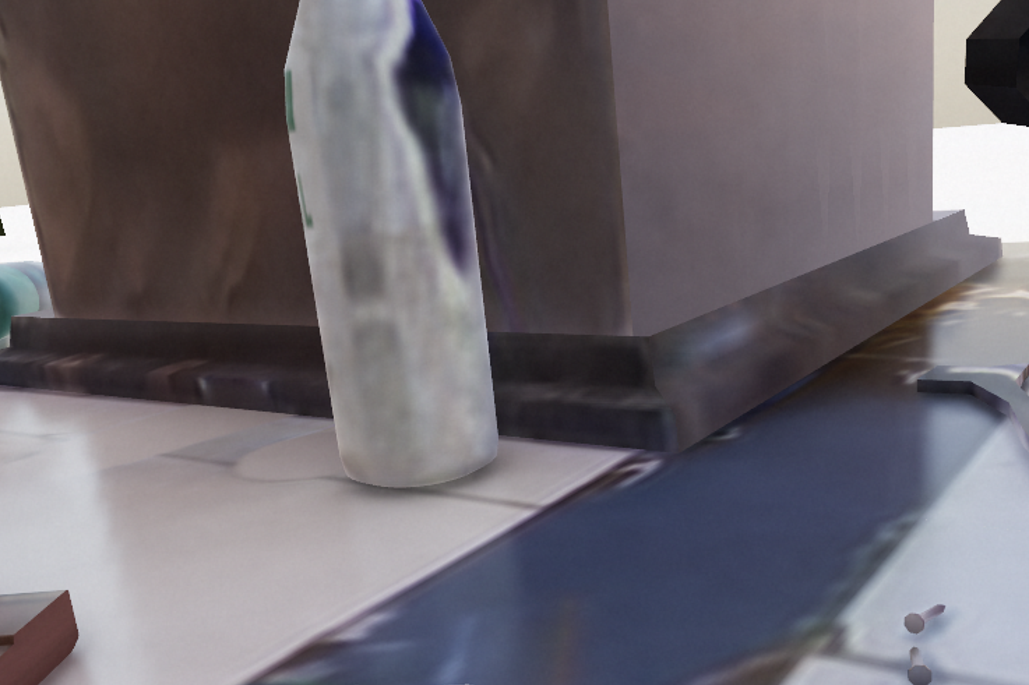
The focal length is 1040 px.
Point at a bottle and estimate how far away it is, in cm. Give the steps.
Pixel: (415, 179)
Edges: (300, 206), (470, 187)
Size in the image = √((470 - 300)² + (206 - 187)²) = 171 px
Actual size ≈ 6.1 cm
Depth = focal length × actual size / size in the image = 1040 × 6.1 / 171 = 37.1 cm
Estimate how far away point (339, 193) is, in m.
0.357
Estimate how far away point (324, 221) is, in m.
0.364
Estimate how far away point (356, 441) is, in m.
0.388
